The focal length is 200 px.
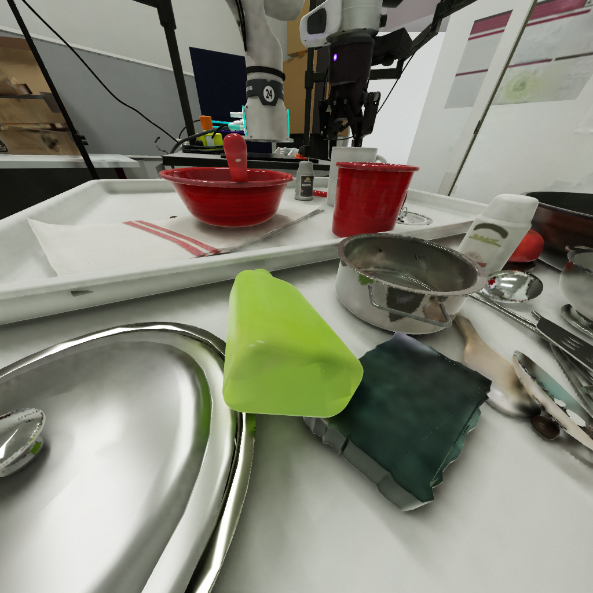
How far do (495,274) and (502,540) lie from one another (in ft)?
0.591

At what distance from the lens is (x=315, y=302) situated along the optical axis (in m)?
0.155

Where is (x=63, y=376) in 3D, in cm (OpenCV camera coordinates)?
(-7.6, 2.6, 6.5)

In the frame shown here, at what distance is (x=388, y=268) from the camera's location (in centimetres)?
19.5

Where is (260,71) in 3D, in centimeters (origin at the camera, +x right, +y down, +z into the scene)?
(-10.2, -64.5, 57.0)

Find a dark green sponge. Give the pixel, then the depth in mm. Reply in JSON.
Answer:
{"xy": [414, 387], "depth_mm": 82}

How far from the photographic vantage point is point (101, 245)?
171 millimetres

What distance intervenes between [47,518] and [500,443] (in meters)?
0.143

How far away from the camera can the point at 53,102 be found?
103.6cm

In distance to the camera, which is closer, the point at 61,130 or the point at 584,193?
the point at 584,193

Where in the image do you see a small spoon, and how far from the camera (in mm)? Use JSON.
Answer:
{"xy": [551, 391], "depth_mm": 102}

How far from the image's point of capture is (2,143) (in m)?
1.078

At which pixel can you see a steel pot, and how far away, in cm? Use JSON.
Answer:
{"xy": [432, 286], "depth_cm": 17.2}

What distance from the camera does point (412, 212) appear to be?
0.385 m

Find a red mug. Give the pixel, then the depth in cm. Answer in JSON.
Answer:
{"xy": [368, 200], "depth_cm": 21.5}

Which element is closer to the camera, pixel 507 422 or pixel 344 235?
pixel 507 422

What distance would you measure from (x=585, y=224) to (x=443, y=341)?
0.192 metres

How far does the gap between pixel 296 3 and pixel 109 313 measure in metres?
0.918

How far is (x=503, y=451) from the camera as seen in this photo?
81mm

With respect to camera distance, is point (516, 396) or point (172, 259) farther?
point (172, 259)

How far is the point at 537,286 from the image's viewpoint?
0.499 ft

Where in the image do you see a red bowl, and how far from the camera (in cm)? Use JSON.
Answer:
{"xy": [243, 202], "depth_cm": 22.2}
